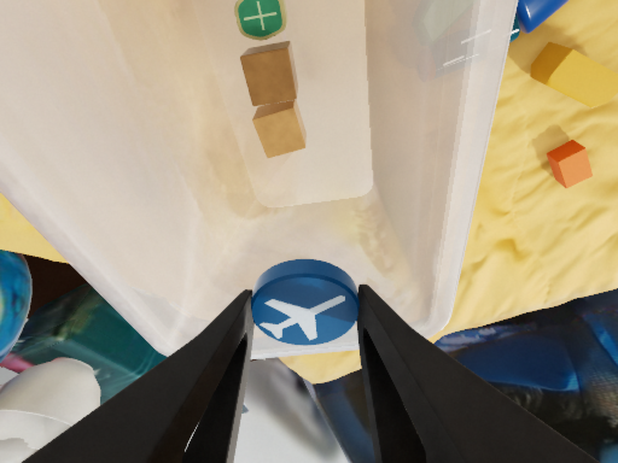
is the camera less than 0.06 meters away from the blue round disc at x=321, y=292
no

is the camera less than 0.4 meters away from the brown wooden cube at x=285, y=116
yes

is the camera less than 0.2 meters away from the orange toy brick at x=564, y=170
no

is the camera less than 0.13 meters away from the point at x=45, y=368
no

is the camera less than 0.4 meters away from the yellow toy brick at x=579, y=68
yes

